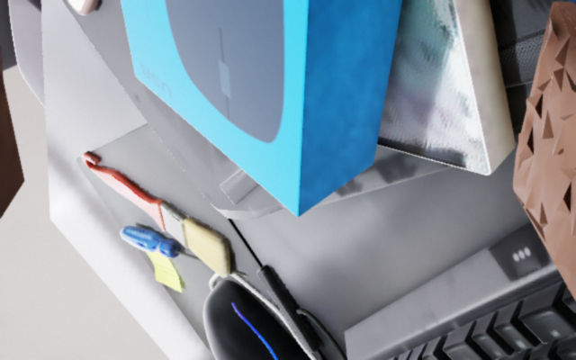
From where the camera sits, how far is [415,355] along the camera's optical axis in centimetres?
36.7

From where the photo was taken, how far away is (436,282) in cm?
35.0

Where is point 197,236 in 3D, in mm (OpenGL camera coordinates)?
(-72, -45, -541)

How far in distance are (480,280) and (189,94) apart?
0.536 feet

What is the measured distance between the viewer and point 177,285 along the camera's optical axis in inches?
26.50

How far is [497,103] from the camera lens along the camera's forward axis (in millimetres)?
221

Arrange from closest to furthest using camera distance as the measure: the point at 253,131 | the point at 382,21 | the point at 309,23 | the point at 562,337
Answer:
the point at 309,23, the point at 382,21, the point at 253,131, the point at 562,337

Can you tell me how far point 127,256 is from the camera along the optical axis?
77.6 cm

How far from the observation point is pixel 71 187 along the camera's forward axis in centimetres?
77.4

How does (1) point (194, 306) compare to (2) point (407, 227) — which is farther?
(1) point (194, 306)

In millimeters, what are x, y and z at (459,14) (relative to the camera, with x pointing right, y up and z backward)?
(50, 48, -197)

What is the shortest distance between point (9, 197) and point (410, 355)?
0.322 metres

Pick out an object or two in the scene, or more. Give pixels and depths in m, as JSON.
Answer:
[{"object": "yellow sticky note", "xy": [158, 261], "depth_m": 0.680}, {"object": "paint brush", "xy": [201, 244], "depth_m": 0.544}, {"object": "slim black bar", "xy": [311, 345], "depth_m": 0.511}, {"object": "blue screwdriver", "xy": [151, 245], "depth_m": 0.619}]

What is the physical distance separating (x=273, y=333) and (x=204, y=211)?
11.2 centimetres

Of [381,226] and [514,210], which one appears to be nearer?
[514,210]

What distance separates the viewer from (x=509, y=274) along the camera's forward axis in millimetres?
296

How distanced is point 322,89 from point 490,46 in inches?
2.24

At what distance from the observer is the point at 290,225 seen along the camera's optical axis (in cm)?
43.9
